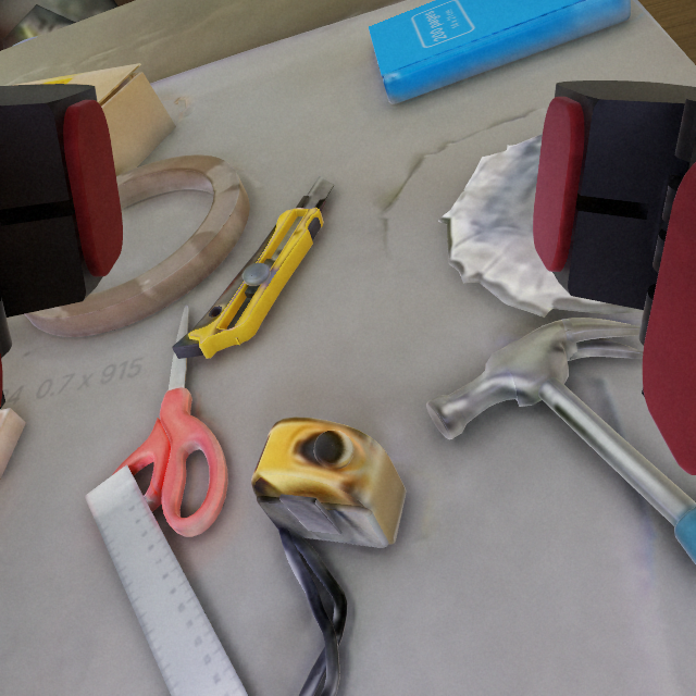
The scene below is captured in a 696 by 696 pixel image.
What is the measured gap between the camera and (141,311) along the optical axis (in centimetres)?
49.6

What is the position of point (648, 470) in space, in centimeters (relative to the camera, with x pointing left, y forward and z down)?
(-12.4, 27.8, 5.0)

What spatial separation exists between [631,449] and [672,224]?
224 mm

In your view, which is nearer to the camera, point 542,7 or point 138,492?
point 138,492

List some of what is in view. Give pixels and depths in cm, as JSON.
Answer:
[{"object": "steel ruler", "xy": [171, 603], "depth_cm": 31.7}, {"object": "red handled scissors", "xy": [168, 431], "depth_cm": 39.6}, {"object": "yellow tape measure", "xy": [352, 471], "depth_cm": 28.6}, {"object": "flat brown ring", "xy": [227, 208], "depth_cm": 53.3}]

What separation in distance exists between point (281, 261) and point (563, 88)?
33.8 centimetres

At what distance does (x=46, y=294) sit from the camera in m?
0.131

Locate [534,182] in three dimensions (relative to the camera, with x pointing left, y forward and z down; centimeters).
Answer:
(-12.5, 45.1, -11.1)

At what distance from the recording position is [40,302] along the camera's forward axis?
0.430 ft

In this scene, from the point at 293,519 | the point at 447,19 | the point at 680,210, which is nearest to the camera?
the point at 680,210

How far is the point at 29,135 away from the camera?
0.120 meters

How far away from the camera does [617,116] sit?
12.0 cm

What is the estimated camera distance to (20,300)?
12.9 cm

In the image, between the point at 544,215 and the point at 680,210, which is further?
the point at 544,215

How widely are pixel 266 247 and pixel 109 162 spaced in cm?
33.6

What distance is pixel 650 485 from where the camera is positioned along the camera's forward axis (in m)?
0.274

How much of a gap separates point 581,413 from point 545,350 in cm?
4.0

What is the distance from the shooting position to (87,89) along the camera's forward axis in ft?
0.474
